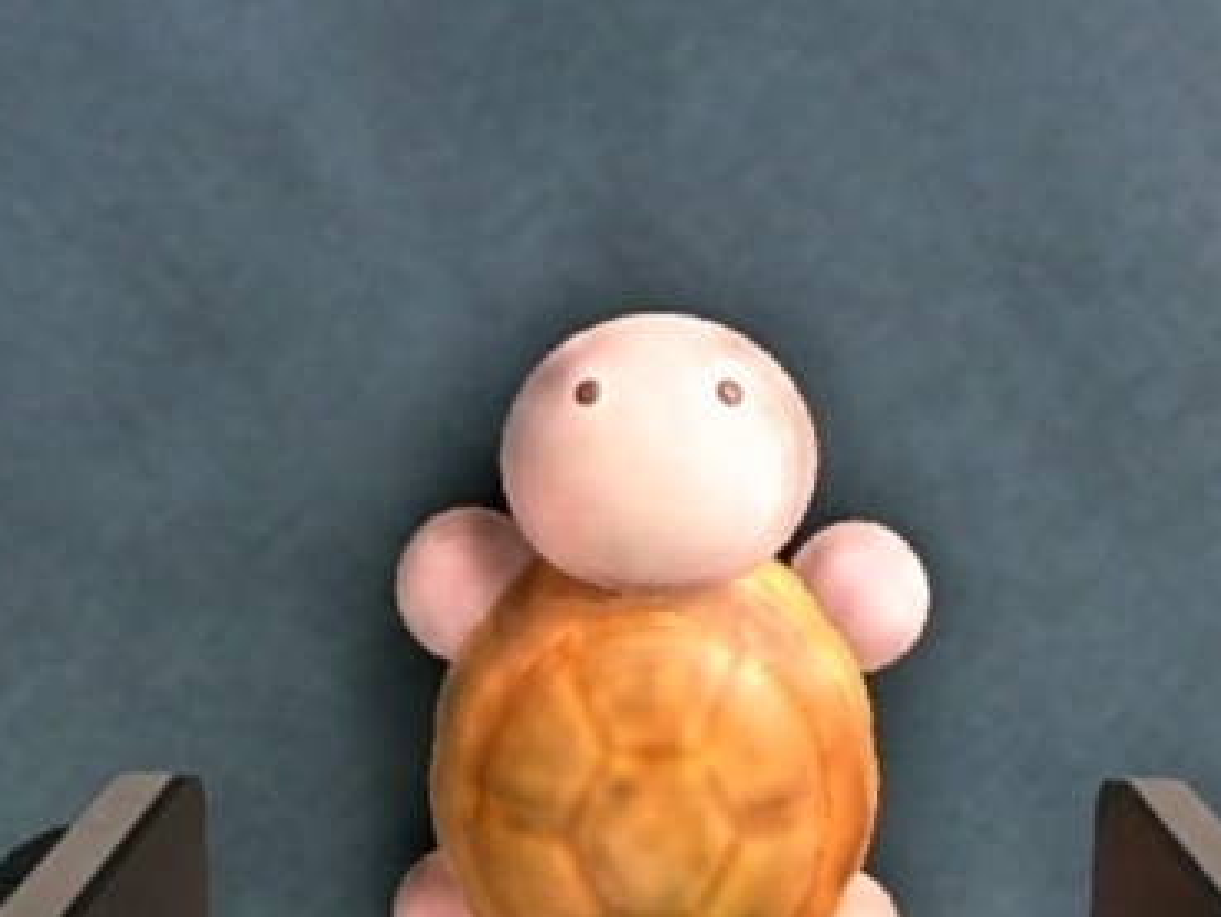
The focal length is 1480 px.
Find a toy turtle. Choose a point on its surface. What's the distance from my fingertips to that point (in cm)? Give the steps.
Where the fingertips would meet: pixel (650, 845), depth ≈ 14.8 cm
Toy turtle: pixel (670, 743), depth ≈ 14.6 cm
Forward = object depth - fingertip depth = 14.6 - 14.8 = -0.2 cm
Right of the fingertips ≈ 0.2 cm
Down from the fingertips ≈ -1.1 cm
Straight-line distance = √(forward² + right² + down²) = √((-0.2)² + 0.2² + (-1.1)²) = 1.1 cm
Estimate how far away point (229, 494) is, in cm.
17.0
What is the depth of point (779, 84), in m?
0.163
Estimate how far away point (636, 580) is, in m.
0.149
